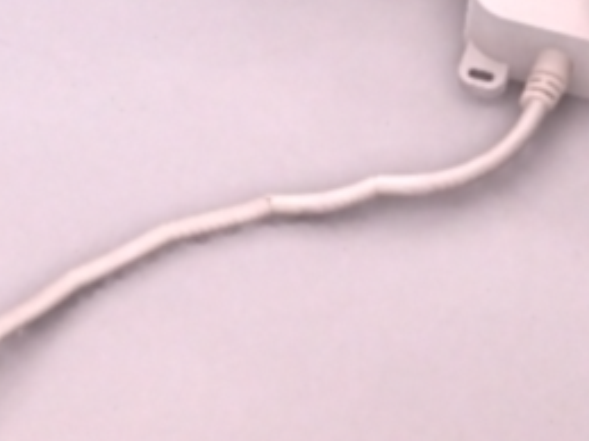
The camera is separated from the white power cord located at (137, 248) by 42 inches.
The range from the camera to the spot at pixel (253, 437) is 40 inches.
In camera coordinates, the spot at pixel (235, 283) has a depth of 42 inches.
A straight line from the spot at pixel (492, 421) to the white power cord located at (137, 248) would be 5 inches long.
